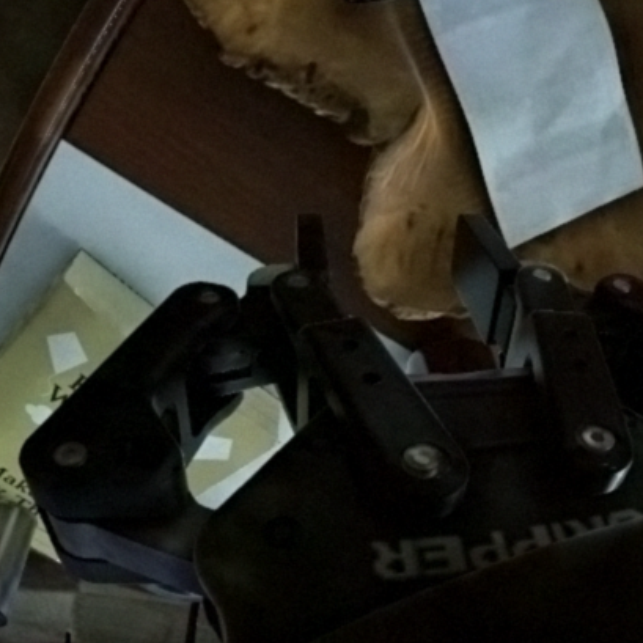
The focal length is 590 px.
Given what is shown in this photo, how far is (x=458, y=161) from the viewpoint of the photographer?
23.4 centimetres

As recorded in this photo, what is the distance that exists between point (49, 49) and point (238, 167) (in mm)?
472

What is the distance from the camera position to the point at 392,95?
19.5cm

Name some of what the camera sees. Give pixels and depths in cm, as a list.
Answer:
- cylinder (8, 551): 30.3 cm

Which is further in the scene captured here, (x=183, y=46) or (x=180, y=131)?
(x=180, y=131)

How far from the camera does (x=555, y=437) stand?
78 millimetres

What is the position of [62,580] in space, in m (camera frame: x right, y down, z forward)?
(-0.554, 0.597, 1.137)

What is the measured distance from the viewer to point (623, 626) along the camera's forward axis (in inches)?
1.33

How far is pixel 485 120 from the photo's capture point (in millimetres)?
222

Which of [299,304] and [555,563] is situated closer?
[555,563]

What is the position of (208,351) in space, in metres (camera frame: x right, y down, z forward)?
(-0.022, 0.006, 0.115)

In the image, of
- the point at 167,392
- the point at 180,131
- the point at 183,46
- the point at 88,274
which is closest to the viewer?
the point at 167,392

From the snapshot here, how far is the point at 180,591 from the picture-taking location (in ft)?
1.341

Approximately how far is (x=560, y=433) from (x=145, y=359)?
0.218 ft

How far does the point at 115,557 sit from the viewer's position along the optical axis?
0.080m

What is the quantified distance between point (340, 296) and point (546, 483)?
22.3cm

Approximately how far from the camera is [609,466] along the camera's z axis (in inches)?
2.80

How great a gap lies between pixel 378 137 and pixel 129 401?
0.481 feet
